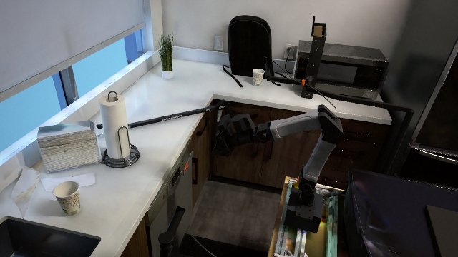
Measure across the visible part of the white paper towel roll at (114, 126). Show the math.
Real size ≈ 10.2 cm
Endpoints: (103, 128), (127, 124)
Apparent size = √((127 - 103)² + (128 - 124)²) = 24 px
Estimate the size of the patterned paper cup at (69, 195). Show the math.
Real size ≈ 13.0 cm
Endpoints: (62, 182), (79, 211)
Apparent size = √((79 - 62)² + (211 - 182)²) = 34 px
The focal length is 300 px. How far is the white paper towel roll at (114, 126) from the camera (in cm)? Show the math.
Depth = focal length × real size / apparent size = 300 × 10.2 / 24 = 127.5 cm
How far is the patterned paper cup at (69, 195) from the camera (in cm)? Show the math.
Depth = focal length × real size / apparent size = 300 × 13.0 / 34 = 114.7 cm
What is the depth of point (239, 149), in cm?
238.8
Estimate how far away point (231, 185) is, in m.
2.625
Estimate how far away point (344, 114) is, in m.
2.028
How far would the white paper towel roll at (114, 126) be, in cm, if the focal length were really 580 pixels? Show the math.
Depth = focal length × real size / apparent size = 580 × 10.2 / 24 = 246.5 cm
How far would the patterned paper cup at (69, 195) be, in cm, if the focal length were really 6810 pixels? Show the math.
Depth = focal length × real size / apparent size = 6810 × 13.0 / 34 = 2603.8 cm
